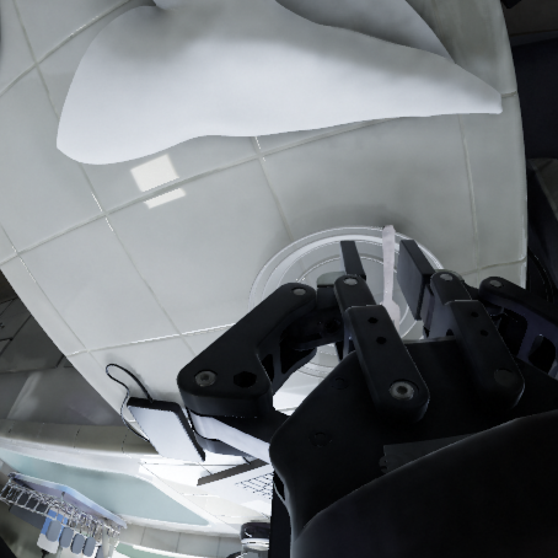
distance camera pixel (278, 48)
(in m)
0.168 metres

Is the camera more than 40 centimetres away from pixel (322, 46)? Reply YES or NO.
NO

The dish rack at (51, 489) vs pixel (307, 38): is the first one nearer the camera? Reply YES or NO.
NO

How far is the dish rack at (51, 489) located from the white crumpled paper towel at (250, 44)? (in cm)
140.5 centimetres

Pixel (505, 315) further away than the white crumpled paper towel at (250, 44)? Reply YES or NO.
NO

